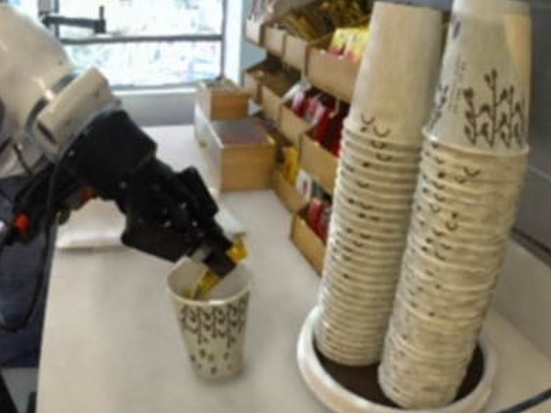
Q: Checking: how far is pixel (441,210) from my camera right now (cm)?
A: Estimated at 34.9 cm.
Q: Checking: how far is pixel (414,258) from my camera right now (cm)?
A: Estimated at 38.2 cm.
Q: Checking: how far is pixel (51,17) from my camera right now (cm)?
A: Estimated at 119.8 cm.
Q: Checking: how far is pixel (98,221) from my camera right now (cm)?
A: Estimated at 76.6 cm.
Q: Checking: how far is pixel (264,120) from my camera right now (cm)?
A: Estimated at 117.5 cm.
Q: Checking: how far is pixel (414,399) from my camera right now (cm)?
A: Estimated at 42.4 cm.
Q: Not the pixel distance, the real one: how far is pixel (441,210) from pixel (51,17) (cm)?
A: Close to 128.4 cm.
